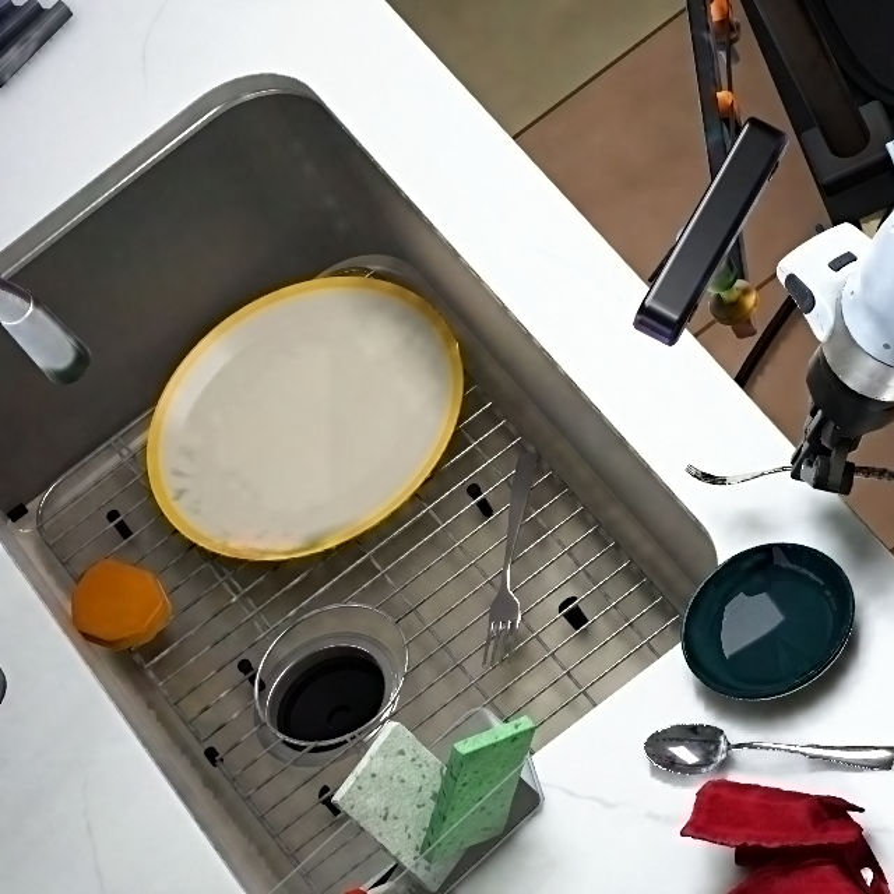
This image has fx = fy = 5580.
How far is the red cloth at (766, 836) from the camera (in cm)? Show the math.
True span: about 12.5 cm
Edge pixels: (680, 836), (862, 836)
Apparent span = 862 - 680 = 182 px
Depth = focal length * true span / apparent span = 5580 * 12.5 / 182 = 383.2 cm
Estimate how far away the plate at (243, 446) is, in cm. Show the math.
True span: about 27.3 cm
Edge pixels: (153, 494), (456, 343)
Apparent span = sqrt((456 - 153)^2 + (494 - 343)^2) = 339 px
Depth = focal length * true span / apparent span = 5580 * 27.3 / 339 = 449.4 cm
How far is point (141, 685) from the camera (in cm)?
444.5
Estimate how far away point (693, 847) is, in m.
3.870
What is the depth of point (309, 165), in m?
4.514
